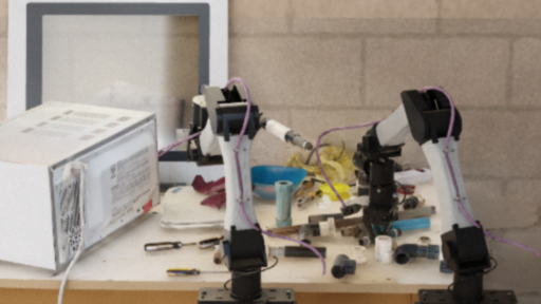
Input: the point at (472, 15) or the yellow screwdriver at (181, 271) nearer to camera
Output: the yellow screwdriver at (181, 271)
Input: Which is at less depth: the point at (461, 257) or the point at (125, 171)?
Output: the point at (461, 257)
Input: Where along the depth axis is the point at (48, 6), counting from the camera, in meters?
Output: 3.22 meters
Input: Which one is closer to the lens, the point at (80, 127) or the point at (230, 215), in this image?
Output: the point at (230, 215)
